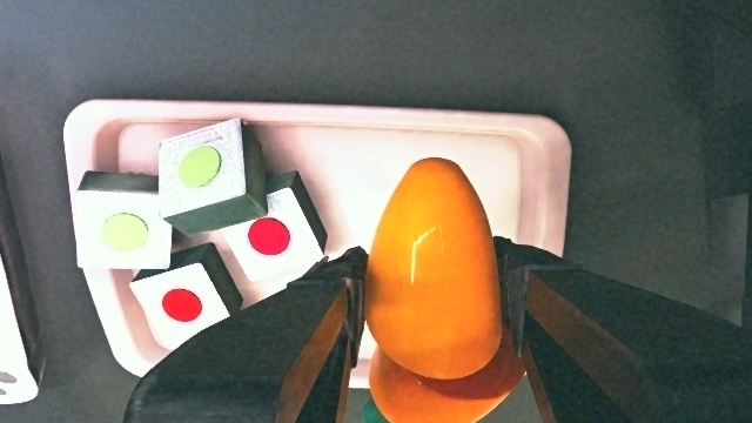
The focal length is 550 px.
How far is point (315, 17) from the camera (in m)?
0.220
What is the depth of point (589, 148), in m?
0.243
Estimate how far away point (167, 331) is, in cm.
26.1
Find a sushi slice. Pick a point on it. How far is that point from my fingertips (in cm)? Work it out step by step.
Where the fingertips would meet: at (428, 257), depth: about 14.5 cm
Sushi slice: at (225, 180), depth: about 21.2 cm
Ahead = object depth - fingertip depth = 21.2 - 14.5 = 6.7 cm
Right of the fingertips: about -7.3 cm
Down from the fingertips: about -2.4 cm
Distance = sqrt(ahead^2 + right^2 + down^2) = sqrt(6.7^2 + (-7.3)^2 + (-2.4)^2) = 10.2 cm
